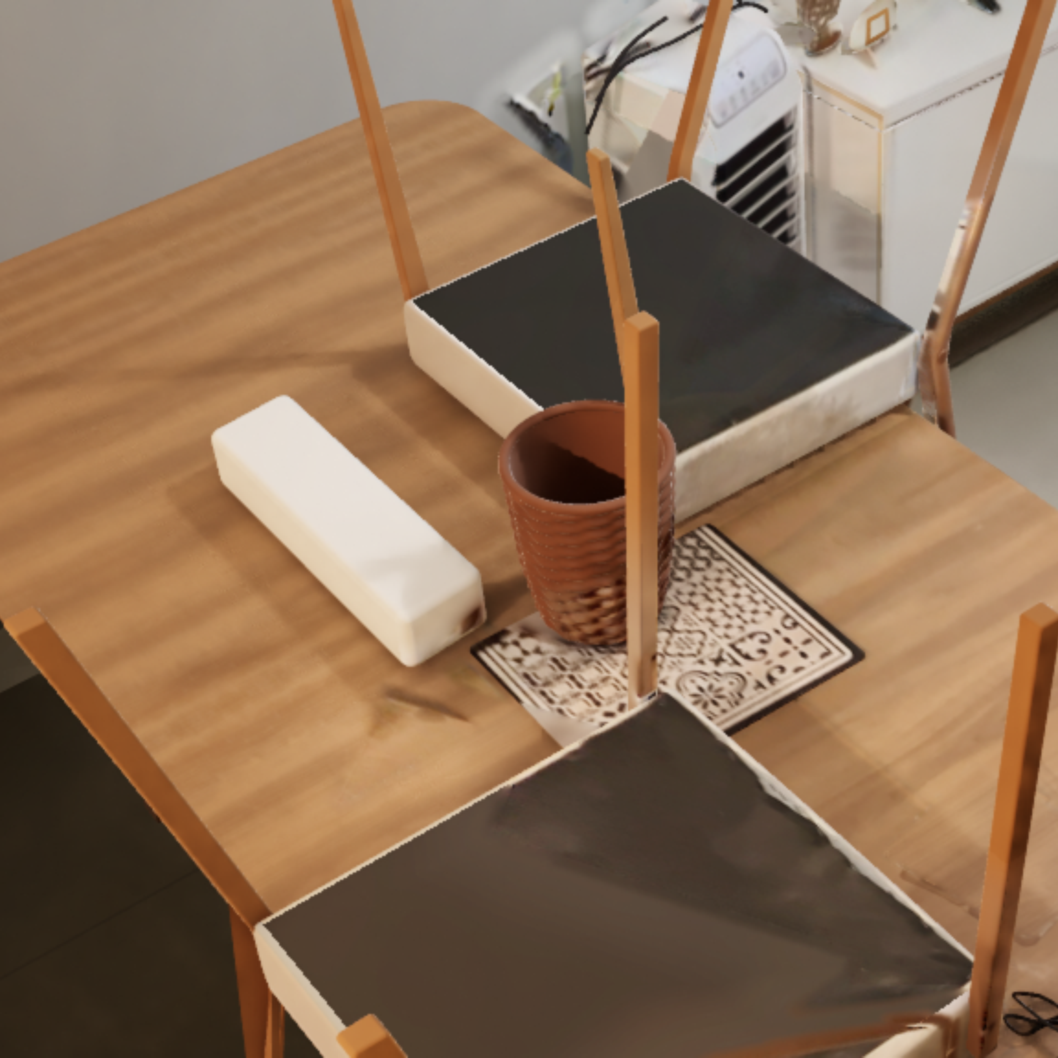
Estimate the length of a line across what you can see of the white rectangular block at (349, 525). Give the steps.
Real span: about 11.1 cm
Endpoints: (308, 567), (387, 488)
Span in pixels = sqrt((387 - 308)^2 + (567 - 488)^2) = 112 px
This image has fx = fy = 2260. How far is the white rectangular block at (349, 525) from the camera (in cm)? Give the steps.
Depth = focal length * real span / span in pixels = 2260 * 11.1 / 112 = 224.0 cm
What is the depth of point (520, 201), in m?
2.767
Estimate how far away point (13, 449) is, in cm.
244.4
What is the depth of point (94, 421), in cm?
247.4
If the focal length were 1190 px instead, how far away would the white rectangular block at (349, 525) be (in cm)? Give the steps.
Depth = focal length * real span / span in pixels = 1190 * 11.1 / 112 = 117.9 cm
